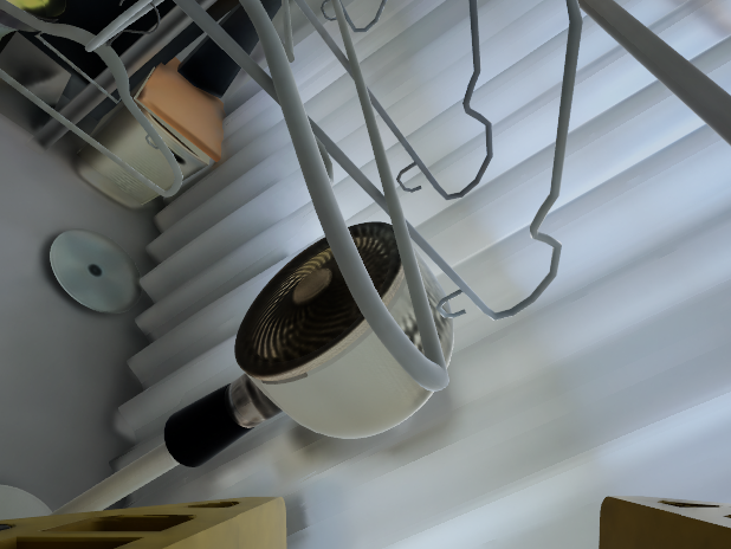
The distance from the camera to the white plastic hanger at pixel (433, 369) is 182 mm.
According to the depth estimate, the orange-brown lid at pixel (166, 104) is 1806 mm from the camera.
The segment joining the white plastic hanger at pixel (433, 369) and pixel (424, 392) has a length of 447 mm.
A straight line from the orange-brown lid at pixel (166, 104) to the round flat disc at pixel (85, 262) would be 585 mm long.
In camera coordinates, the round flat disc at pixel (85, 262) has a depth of 1627 mm.
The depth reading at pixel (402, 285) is 791 mm.
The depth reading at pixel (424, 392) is 614 mm.
